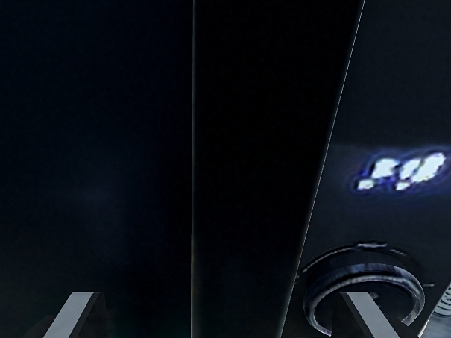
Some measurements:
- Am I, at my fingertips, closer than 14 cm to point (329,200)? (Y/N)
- Y
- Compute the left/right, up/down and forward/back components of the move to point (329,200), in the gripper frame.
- right by 3.9 cm / up by 1.8 cm / forward by 4.4 cm
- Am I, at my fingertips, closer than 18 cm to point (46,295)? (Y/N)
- Y
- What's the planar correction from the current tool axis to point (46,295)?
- left by 7.4 cm / down by 3.4 cm
